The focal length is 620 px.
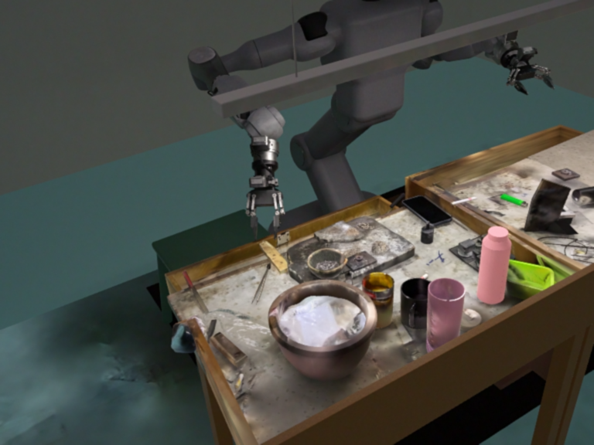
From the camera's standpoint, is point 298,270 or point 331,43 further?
point 331,43

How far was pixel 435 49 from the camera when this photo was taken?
4.255ft

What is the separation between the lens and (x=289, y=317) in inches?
53.17

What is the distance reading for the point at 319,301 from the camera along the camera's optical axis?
138.5 centimetres

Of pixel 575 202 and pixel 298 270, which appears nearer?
pixel 298 270

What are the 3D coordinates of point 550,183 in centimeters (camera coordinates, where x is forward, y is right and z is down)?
(156.8, 64.5, -9.9)

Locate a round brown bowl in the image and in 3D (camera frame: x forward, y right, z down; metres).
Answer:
(298, 317), at (1.351, 0.003, 0.209)

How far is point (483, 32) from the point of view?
1350mm

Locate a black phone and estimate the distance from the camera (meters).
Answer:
(434, 217), 1.744 meters

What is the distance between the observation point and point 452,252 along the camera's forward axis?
5.339ft

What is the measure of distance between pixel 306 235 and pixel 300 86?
0.812 m

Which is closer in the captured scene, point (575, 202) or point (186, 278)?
point (186, 278)

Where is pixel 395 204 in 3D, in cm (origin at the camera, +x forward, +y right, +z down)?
(192.2, 30.8, -5.7)

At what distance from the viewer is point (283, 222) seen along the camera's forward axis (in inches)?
103.95

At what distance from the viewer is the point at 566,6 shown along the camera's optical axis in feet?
4.785

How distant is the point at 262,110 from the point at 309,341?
2.044 feet

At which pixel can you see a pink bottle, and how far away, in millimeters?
(496, 256), 1380 millimeters

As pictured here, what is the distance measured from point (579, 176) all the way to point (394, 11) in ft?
2.532

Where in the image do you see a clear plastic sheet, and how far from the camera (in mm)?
(261, 333), 1412 mm

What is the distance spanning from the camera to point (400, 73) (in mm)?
2031

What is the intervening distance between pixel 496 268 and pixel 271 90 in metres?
0.667
